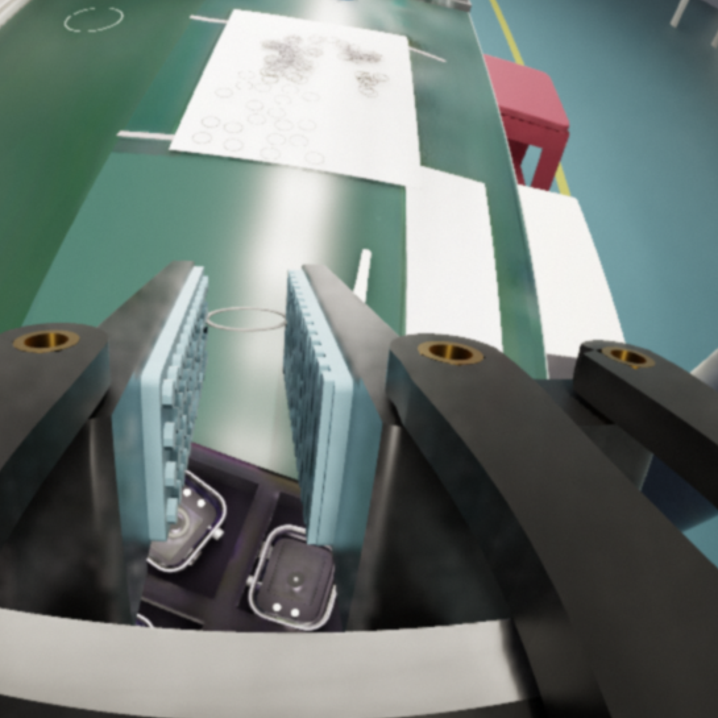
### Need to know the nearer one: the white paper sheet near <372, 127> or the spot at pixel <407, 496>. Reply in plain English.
The closer one is the spot at pixel <407, 496>.

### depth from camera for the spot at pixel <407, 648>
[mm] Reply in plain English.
24 mm from the camera.

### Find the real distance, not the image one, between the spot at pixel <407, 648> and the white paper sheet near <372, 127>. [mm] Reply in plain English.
About 544 mm apart.

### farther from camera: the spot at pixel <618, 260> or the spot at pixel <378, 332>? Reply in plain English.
The more distant is the spot at pixel <618, 260>.

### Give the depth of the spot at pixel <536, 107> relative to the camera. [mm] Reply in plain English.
About 1167 mm from the camera.

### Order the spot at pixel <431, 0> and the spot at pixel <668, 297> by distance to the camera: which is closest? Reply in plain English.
Pretty sure it's the spot at pixel <431, 0>.

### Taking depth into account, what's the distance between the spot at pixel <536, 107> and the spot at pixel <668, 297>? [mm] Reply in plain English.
Around 846 mm, point to point.

